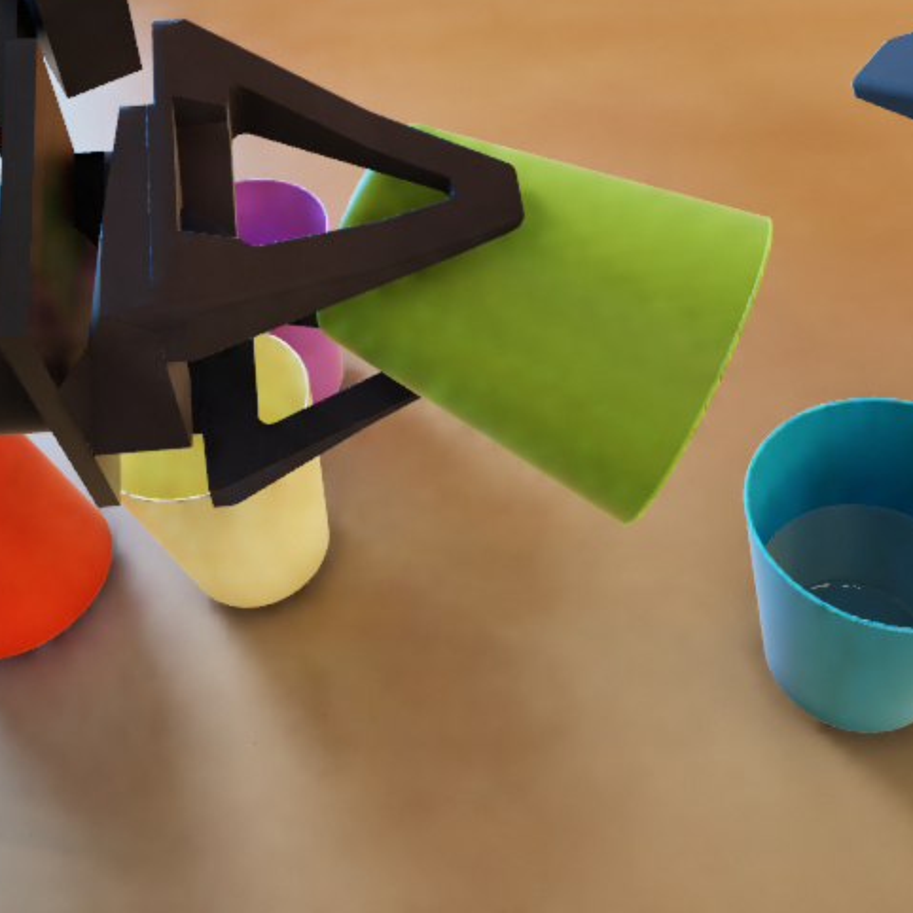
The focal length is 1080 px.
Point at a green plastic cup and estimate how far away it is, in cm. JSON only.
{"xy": [521, 353], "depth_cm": 22.4}
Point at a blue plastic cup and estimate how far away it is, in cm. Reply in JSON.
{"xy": [834, 489], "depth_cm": 34.5}
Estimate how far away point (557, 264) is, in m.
0.221
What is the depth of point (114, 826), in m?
0.356
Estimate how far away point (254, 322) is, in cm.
20.2
